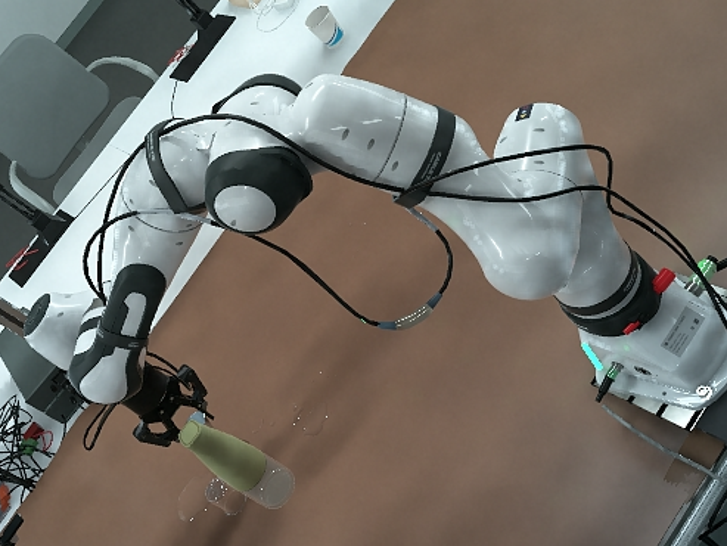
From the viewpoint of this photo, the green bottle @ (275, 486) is 5.1 ft away.
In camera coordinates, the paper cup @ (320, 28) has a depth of 7.2 ft.
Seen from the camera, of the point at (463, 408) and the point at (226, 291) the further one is the point at (226, 291).
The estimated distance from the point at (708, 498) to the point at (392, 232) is 2.5 ft.
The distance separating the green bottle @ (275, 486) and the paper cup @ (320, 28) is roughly 3.7 ft.
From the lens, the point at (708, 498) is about 4.0 ft away.
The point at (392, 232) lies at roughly 5.8 ft from the camera.
